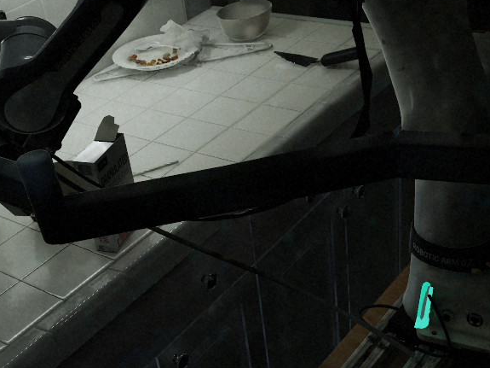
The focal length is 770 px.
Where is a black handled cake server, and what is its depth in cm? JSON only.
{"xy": [349, 55], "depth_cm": 165.6}
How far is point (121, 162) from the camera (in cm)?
121.7
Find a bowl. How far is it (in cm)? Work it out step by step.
Location: (245, 14)
Opposite edges: (218, 19), (270, 19)
Apparent size = 270 - 218 = 52 px
Actual size ≈ 12.7 cm
Distance = focal length * actual size / apparent size = 770 * 12.7 / 52 = 188.1 cm
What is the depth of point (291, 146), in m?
1.47
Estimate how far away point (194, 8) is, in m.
2.11
